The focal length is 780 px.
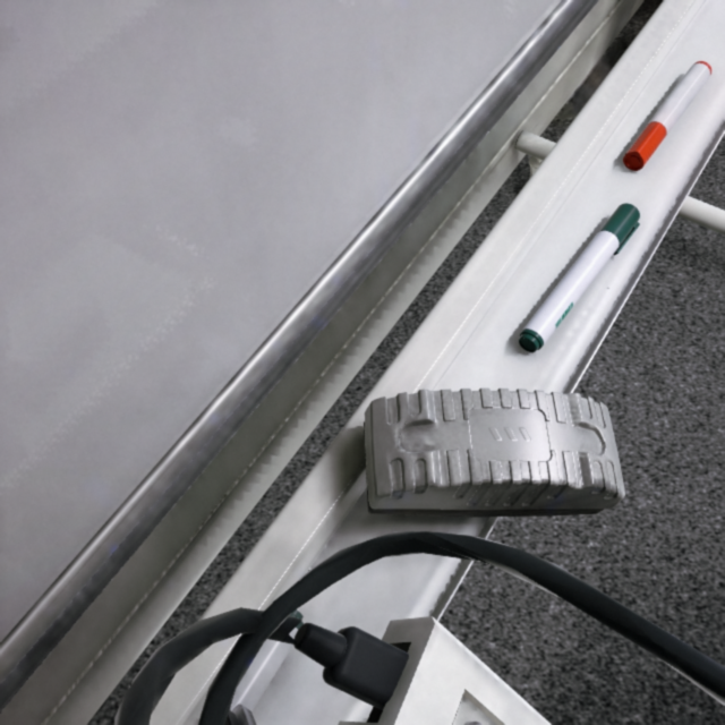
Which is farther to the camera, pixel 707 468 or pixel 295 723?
pixel 707 468

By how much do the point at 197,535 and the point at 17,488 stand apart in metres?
0.894

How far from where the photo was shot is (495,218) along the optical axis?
147.8 cm

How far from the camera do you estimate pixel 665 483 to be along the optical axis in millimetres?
1174

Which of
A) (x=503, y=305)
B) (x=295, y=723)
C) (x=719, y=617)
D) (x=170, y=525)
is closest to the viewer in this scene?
(x=295, y=723)

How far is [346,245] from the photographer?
0.250 meters

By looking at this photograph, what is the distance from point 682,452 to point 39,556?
1170 millimetres

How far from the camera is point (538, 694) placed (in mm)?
1013

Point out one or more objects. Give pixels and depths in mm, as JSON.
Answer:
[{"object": "green capped marker", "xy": [539, 337], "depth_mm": 497}, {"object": "red capped marker", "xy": [700, 69], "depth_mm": 639}]

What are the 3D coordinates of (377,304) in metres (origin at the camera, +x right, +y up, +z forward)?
(0.024, 0.092, 1.228)

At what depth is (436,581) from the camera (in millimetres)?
426

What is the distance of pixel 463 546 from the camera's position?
0.540 ft

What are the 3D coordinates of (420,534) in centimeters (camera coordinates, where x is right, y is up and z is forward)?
(1.3, -3.8, 17.3)

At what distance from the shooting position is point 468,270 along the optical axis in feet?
1.688

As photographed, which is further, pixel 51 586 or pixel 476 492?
pixel 476 492

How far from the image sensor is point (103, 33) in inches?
5.32

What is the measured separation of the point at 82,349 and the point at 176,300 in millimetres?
28

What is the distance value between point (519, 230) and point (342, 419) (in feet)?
2.445
